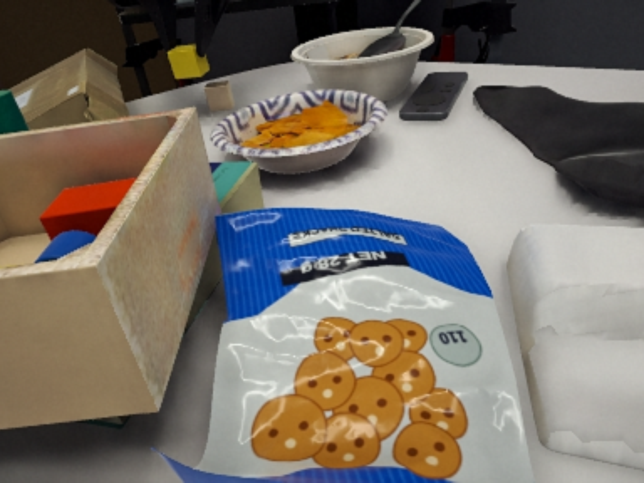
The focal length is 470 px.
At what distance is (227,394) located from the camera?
0.176m

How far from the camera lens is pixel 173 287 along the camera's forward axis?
17.9cm

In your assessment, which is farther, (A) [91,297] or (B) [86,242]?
(B) [86,242]

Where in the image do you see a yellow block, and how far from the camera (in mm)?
(190, 61), 494 mm

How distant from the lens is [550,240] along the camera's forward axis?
22.1cm

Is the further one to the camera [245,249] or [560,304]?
[245,249]

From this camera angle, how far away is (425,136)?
0.424m

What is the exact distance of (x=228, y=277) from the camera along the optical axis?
222mm

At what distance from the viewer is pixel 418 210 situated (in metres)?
0.320

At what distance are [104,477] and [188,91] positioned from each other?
0.587m

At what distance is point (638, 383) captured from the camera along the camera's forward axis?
177 millimetres

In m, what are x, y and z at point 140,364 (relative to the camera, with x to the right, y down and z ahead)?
(-0.056, 0.038, 0.144)

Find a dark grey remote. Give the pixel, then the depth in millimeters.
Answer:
(436,103), 466 millimeters

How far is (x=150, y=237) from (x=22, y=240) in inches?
5.65

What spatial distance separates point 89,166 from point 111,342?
13.7 centimetres

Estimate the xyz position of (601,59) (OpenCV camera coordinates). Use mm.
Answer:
(831, -542, 1422)

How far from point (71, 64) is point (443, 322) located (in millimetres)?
542

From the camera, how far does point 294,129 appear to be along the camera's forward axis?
0.420 metres

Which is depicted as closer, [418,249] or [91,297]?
[91,297]
